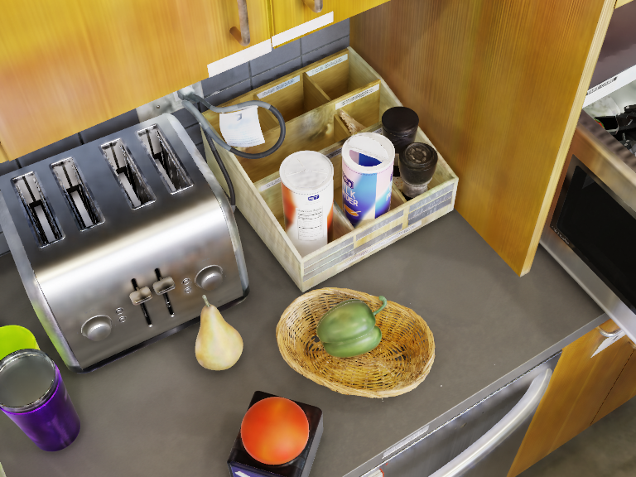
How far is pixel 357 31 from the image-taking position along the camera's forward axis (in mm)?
1387

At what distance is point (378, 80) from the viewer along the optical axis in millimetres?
1358

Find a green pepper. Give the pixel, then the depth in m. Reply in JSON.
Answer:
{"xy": [335, 334], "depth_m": 1.140}

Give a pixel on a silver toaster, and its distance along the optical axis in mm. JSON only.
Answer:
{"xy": [84, 210], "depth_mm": 1200}

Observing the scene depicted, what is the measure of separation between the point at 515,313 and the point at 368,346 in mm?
249

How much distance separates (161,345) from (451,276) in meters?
0.460

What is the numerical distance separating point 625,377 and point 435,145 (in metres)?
0.783

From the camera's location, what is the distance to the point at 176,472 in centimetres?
110.4

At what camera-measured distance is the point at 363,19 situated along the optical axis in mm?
1350

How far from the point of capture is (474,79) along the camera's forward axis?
114.6cm

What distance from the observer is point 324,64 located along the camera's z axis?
1.398 meters

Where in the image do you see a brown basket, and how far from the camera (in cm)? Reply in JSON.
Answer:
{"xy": [401, 383], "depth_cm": 115.7}

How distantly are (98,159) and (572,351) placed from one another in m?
0.834

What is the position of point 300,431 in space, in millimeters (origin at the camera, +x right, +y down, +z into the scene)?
(-22, 242, 1024)

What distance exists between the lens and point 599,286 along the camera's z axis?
120.6cm

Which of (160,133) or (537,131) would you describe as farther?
(160,133)

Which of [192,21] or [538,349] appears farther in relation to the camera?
[538,349]

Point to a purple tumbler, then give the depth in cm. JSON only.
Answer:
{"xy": [34, 376], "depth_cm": 108.6}

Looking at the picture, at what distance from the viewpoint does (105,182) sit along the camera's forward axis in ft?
3.737

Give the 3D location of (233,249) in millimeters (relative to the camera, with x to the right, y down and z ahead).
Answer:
(-120, 16, 1165)
